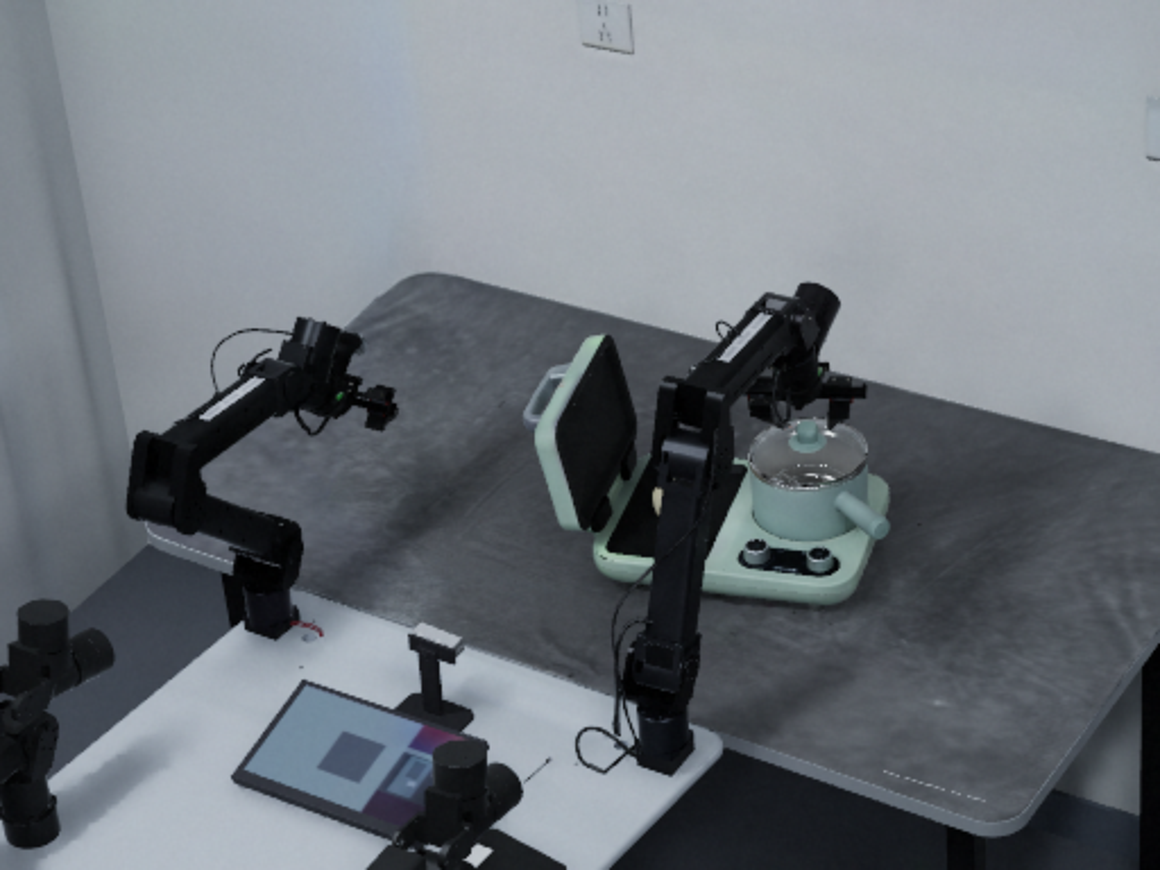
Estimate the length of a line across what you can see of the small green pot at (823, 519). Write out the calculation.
Actual size ≈ 15.8 cm
Edge pixels: (752, 496), (867, 501)
Apparent size = √((867 − 752)² + (501 − 496)²) = 115 px
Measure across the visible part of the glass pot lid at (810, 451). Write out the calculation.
Actual size ≈ 15.4 cm
Edge pixels: (750, 451), (867, 451)
Apparent size = 867 − 750 = 117 px
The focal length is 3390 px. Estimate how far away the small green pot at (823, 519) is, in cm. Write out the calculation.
Distance = focal length × actual size ÷ apparent size = 3390 × 15.8 ÷ 115 = 465.8 cm
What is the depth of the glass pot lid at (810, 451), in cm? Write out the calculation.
Distance = focal length × actual size ÷ apparent size = 3390 × 15.4 ÷ 117 = 446.2 cm
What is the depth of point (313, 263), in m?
5.37
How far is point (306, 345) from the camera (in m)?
4.38
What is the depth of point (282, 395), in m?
4.33
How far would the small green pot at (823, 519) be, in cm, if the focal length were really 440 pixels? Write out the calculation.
Distance = focal length × actual size ÷ apparent size = 440 × 15.8 ÷ 115 = 60.5 cm
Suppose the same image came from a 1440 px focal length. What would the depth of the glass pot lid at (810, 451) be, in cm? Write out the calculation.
Distance = focal length × actual size ÷ apparent size = 1440 × 15.4 ÷ 117 = 189.5 cm
